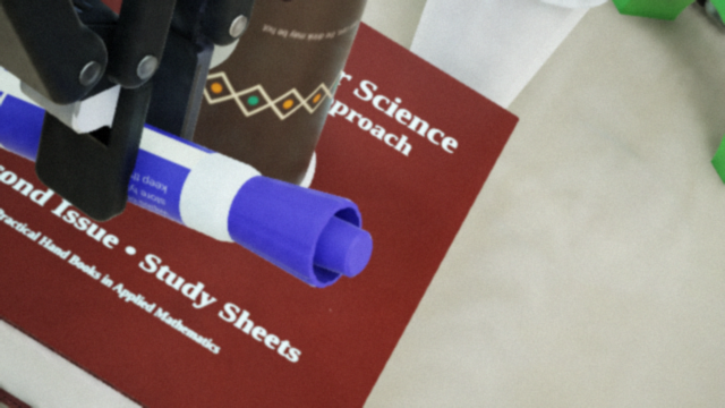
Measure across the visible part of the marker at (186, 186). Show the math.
Real size ≈ 1.7 cm
Endpoints: (172, 220), (203, 147)
Size in the image = sqrt((203 - 172)^2 + (220 - 147)^2) = 79 px
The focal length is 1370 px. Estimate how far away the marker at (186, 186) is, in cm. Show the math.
Depth = focal length * real size / size in the image = 1370 * 1.7 / 79 = 29.5 cm
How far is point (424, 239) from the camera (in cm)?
52.1
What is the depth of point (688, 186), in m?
0.68
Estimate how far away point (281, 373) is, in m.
0.45
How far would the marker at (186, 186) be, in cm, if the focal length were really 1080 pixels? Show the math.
Depth = focal length * real size / size in the image = 1080 * 1.7 / 79 = 23.2 cm
